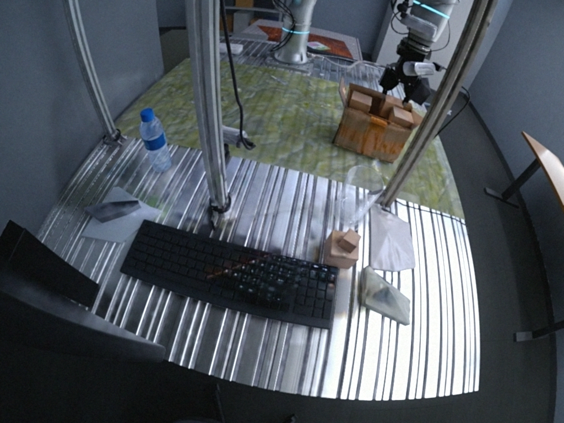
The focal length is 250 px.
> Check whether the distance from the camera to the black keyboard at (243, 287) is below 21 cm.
No
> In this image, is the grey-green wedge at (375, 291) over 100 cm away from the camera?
No
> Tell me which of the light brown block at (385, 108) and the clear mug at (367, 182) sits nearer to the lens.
The clear mug
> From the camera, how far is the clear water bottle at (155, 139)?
52.1 cm
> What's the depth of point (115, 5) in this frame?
48.8 cm
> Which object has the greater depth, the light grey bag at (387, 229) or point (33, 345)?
The light grey bag at (387, 229)
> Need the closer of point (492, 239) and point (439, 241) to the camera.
Point (439, 241)
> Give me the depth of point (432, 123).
41.4 cm
